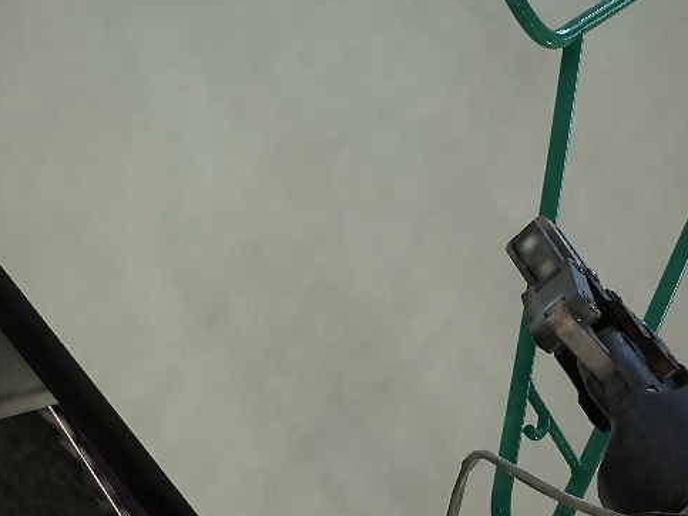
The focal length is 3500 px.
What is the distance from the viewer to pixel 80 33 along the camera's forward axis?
4.744 ft

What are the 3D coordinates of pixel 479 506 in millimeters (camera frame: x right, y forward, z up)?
(61, 1563, -111)

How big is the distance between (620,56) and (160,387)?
0.37 m

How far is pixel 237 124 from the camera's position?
150.1 cm

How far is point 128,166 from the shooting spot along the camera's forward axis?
1.45 metres

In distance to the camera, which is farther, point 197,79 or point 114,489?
point 114,489

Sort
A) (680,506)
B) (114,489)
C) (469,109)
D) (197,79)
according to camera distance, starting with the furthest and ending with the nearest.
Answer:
(114,489) > (469,109) > (197,79) > (680,506)

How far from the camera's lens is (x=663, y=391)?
1.32 m

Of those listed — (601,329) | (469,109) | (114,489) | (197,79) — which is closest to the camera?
(601,329)

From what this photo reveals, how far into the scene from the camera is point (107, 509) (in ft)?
5.96

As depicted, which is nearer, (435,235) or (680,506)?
(680,506)

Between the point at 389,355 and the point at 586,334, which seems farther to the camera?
the point at 389,355

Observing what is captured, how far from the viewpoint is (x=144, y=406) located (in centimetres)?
143.0

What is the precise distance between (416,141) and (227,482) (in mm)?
210

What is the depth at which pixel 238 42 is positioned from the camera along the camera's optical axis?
151.2 centimetres

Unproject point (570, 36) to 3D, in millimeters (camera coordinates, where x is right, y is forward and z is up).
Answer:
(94, 1456, 92)

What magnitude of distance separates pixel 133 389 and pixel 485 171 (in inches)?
10.08

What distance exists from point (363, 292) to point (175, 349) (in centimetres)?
12.0

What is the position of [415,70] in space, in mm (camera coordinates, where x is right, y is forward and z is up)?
(32, 1591, 85)

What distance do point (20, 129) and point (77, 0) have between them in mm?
69

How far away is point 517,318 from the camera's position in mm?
1607

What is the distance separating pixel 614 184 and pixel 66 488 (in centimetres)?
79.0

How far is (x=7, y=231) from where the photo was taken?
139.6 centimetres
